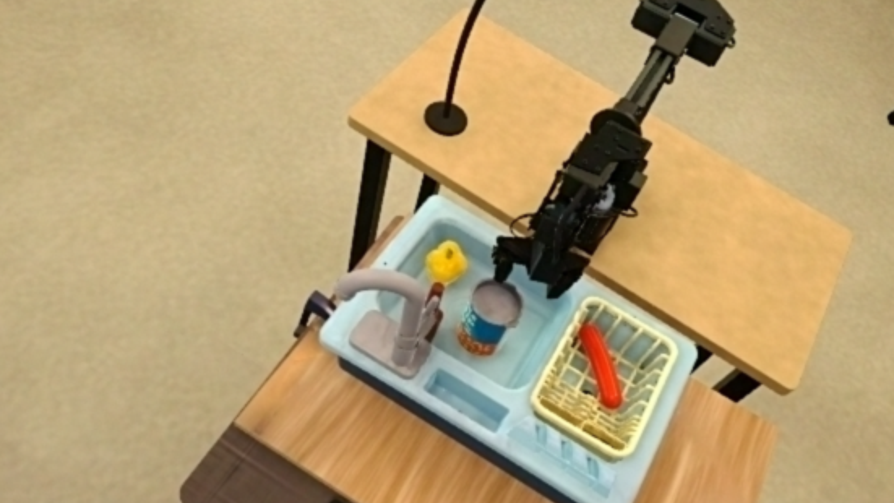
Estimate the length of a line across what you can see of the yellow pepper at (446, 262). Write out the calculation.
Actual span ≈ 5.2 cm
Edges: (428, 275), (461, 253)
Apparent span = √((461 − 428)² + (275 − 253)²) = 40 px
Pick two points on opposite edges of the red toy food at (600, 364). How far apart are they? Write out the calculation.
Actual span ≈ 11.4 cm
Edges: (586, 324), (616, 408)
Apparent span = √((616 − 586)² + (408 − 324)²) = 89 px
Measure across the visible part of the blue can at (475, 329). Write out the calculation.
Actual span ≈ 6.0 cm
Edges: (461, 319), (501, 347)
Apparent span = √((501 − 461)² + (347 − 319)²) = 49 px
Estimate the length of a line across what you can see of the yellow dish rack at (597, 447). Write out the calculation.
Actual span ≈ 13.0 cm
Edges: (554, 352), (653, 407)
Apparent span = √((653 − 554)² + (407 − 352)²) = 113 px
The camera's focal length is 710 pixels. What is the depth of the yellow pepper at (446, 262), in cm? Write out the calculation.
Distance from the camera = focal length × actual span / apparent span = 710 × 5.2 / 40 = 92.3 cm
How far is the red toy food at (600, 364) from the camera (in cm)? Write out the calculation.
Distance from the camera = focal length × actual span / apparent span = 710 × 11.4 / 89 = 90.9 cm
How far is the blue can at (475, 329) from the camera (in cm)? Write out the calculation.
Distance from the camera = focal length × actual span / apparent span = 710 × 6.0 / 49 = 86.9 cm
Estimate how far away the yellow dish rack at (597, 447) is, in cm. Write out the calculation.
Distance from the camera = focal length × actual span / apparent span = 710 × 13.0 / 113 = 81.7 cm
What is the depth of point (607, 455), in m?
0.802
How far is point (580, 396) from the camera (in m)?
0.854
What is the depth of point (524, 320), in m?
0.927
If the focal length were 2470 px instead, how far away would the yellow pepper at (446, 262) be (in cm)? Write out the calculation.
Distance from the camera = focal length × actual span / apparent span = 2470 × 5.2 / 40 = 321.1 cm
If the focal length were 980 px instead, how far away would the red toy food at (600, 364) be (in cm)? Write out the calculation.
Distance from the camera = focal length × actual span / apparent span = 980 × 11.4 / 89 = 125.5 cm
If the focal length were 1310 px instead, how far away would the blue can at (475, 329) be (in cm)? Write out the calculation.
Distance from the camera = focal length × actual span / apparent span = 1310 × 6.0 / 49 = 160.4 cm
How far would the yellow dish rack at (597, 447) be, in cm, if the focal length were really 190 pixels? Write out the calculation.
Distance from the camera = focal length × actual span / apparent span = 190 × 13.0 / 113 = 21.9 cm
